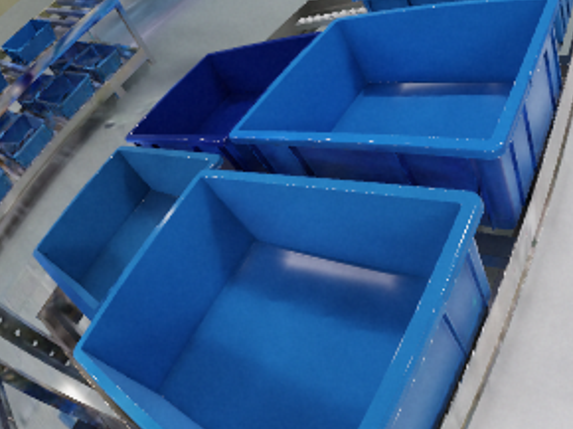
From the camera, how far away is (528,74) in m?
0.48

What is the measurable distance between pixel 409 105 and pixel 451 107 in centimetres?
9.3

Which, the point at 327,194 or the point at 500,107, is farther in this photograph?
the point at 500,107

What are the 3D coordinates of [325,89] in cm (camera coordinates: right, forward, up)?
(7.4, 89.7, 25.0)

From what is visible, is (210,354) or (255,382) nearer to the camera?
(255,382)

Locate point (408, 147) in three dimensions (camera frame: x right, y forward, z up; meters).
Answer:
(0.141, 0.516, 0.079)

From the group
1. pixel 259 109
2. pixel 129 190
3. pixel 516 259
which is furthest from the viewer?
pixel 129 190

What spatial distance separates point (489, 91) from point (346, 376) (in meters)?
0.56

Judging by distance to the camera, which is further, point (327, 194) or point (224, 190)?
point (224, 190)

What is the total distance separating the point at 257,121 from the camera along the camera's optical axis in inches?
31.32

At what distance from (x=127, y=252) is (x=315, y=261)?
53.9 cm

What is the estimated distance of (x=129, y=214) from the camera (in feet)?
3.79

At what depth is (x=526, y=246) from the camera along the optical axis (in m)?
0.55

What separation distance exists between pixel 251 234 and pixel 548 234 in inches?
20.22

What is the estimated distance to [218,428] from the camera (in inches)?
23.51

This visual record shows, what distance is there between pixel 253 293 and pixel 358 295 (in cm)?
19.0

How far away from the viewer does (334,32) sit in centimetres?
89.4

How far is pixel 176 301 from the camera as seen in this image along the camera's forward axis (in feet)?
2.35

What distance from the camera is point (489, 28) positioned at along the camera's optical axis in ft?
2.27

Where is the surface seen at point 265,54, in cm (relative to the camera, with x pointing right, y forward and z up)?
(-6.1, 110.6, 40.0)

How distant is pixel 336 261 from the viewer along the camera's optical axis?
686 mm

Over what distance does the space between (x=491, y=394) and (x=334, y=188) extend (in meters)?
0.37

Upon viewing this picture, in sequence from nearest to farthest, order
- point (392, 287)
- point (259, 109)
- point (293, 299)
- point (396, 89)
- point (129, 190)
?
1. point (392, 287)
2. point (293, 299)
3. point (259, 109)
4. point (396, 89)
5. point (129, 190)
